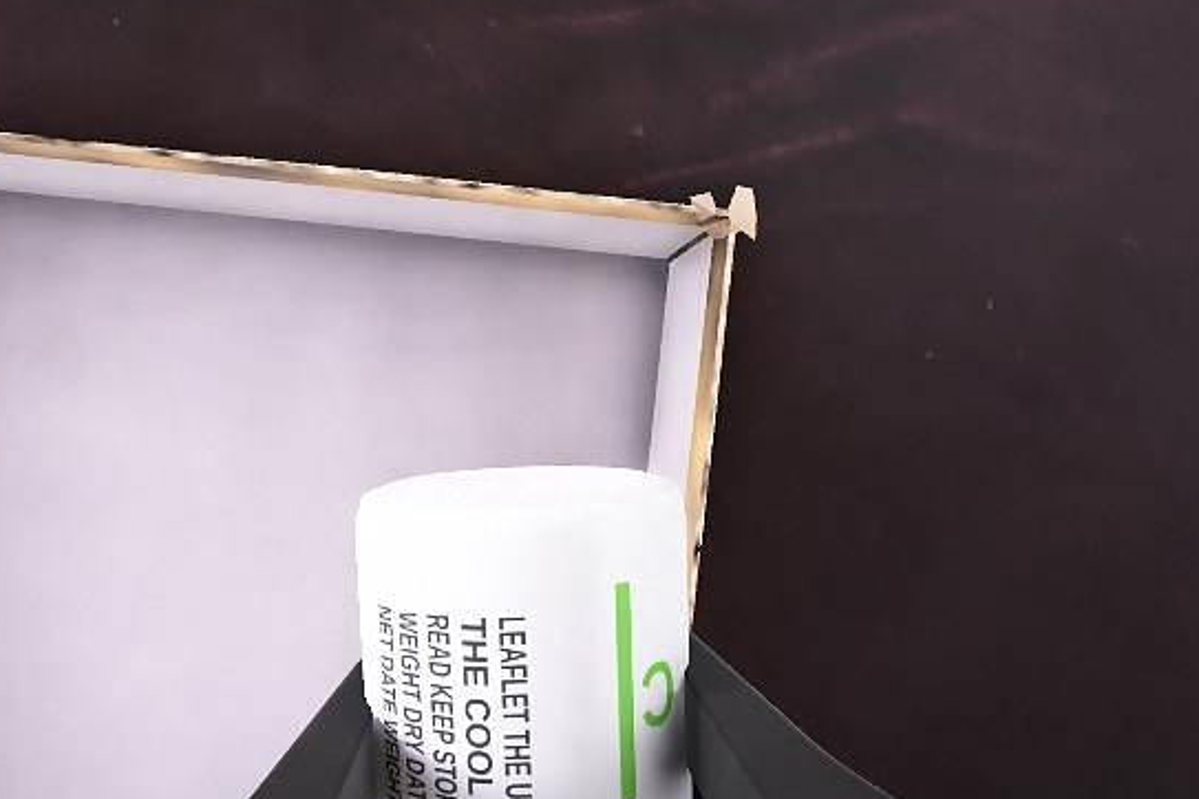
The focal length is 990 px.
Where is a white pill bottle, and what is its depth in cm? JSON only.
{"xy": [548, 563], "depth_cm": 8.5}
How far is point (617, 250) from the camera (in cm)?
19.4
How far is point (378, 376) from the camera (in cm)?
19.7
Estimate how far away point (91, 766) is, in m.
0.20
